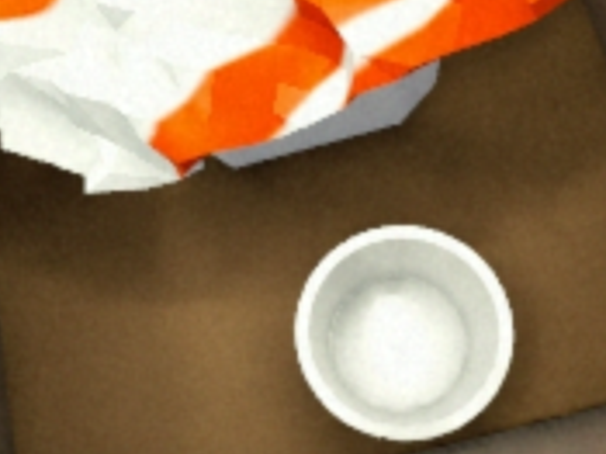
Checking: how far is the small white round container at (393, 292) from the spot at pixel (129, 181)? Report lengths in millimeters. 135 mm.
Let me know the depth of the small white round container at (393, 292). Report lengths in millimeters. 288 mm.
Please tell me the depth of the spot at pixel (15, 67) as seen from the camera. Report lengths in millimeters. 211 mm.
How far back from the lens is the spot at pixel (25, 362)? Report lengths in millimeters. 300 mm.
Distance from the spot at pixel (164, 386) to the spot at pixel (348, 358)? Report lengths in millimeters. 92 mm.
How far do you reckon the spot at pixel (375, 296) is from the spot at pixel (25, 362)? Report lengths in millimeters. 181 mm.
Depth ordering question: the spot at pixel (129, 181) in front of the spot at pixel (379, 161) relative to the camera? Yes.
